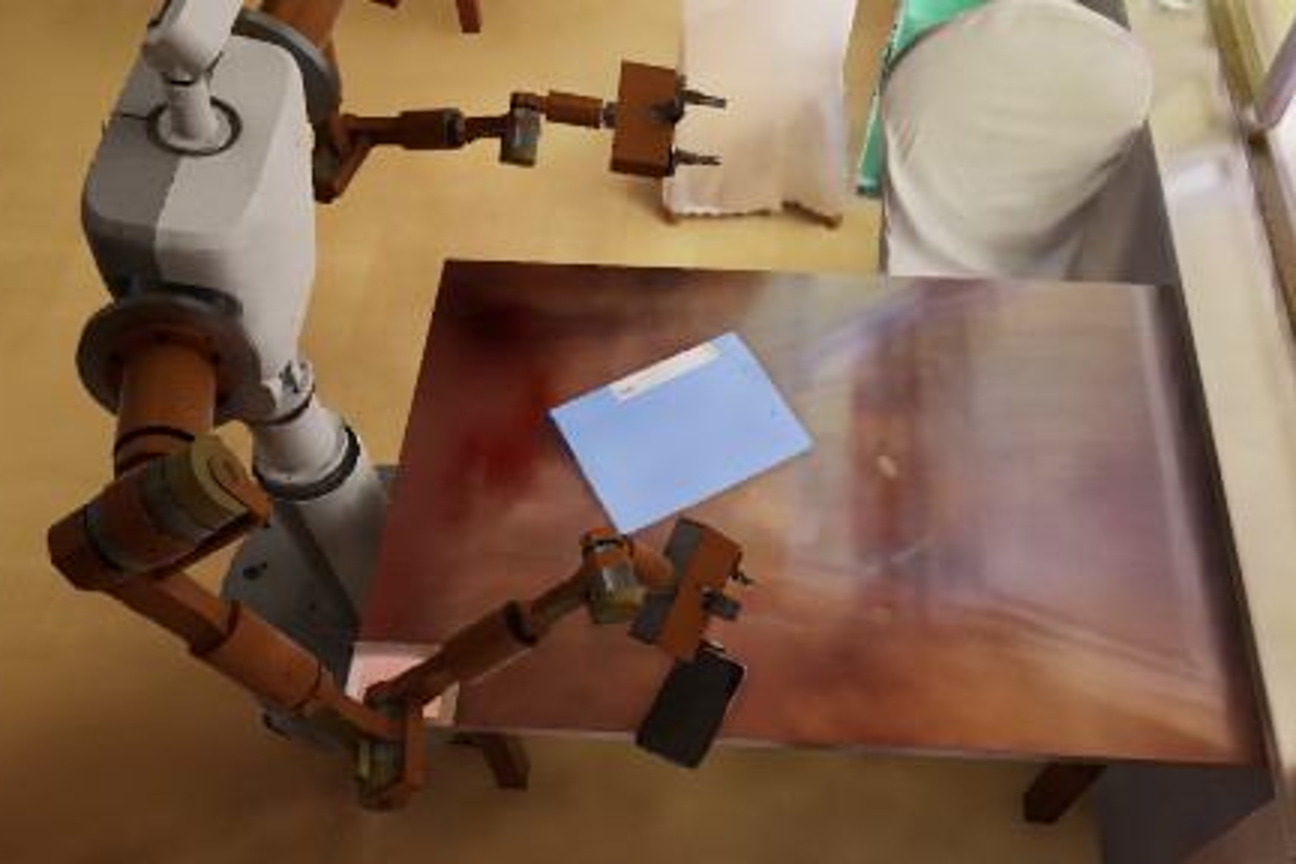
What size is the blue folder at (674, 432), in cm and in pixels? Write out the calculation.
Physical span: about 31.3 cm
Edges: (585, 474), (773, 386)
Span in pixels = sqrt((773 - 585)^2 + (474 - 386)^2) = 208 px
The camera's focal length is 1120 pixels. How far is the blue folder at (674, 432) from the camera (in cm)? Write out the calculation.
Distance = focal length * physical span / span in pixels = 1120 * 31.3 / 208 = 168.5 cm
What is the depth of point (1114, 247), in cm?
218.5
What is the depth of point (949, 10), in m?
2.543
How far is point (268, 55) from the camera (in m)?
1.199
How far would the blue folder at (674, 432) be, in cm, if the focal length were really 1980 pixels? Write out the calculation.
Distance = focal length * physical span / span in pixels = 1980 * 31.3 / 208 = 298.0 cm
